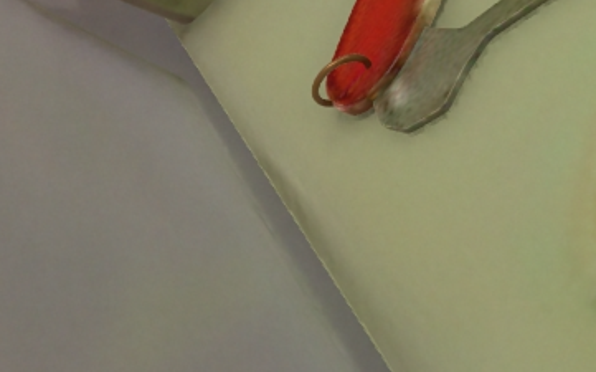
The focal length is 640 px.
- Let me know the depth of point <370, 55>. In centimetres, please. Just the number.
= 13.5
- Point <423, 60> is how far from point <370, 55> in centimetres? Just the number.
= 1.4
- Give me the direct distance from point <368, 20> to point <329, 78>. In centimetres, please. Just the number.
= 1.6
- Would point <368, 20> be more than 20 centimeters from the camera in this shot?
= No
